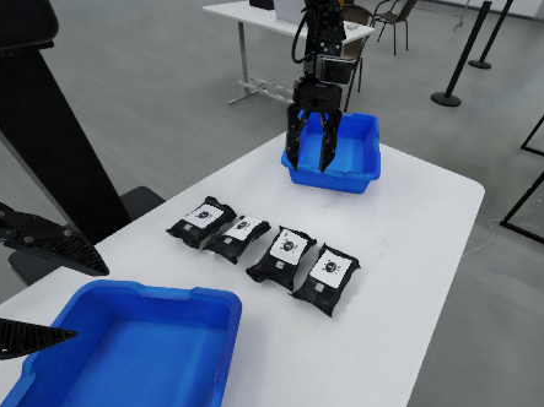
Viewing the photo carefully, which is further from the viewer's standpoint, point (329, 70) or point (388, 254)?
point (388, 254)

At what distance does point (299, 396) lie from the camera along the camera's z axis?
14.83 inches

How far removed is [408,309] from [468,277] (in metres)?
1.174

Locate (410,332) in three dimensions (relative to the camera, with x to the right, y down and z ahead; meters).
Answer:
(0.237, 0.219, 0.425)

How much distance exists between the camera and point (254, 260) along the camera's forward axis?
54.9 centimetres

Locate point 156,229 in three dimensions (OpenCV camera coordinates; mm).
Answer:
(-231, 57, 618)

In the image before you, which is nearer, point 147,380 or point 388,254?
point 147,380

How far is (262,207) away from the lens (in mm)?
655

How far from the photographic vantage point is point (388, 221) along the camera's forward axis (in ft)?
1.998

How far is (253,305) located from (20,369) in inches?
12.92

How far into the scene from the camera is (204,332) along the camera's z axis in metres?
0.451

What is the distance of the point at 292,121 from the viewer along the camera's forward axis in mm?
517

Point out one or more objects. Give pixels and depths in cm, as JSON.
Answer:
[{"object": "black packet", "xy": [289, 243], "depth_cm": 52.2}, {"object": "white table", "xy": [257, 17], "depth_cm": 208.3}]

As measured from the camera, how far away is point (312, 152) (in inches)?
32.01

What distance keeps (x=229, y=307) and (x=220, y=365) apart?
3.32 inches

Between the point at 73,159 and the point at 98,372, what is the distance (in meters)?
0.643

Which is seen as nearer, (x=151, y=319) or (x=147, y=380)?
(x=147, y=380)

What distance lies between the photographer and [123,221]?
1.088 metres
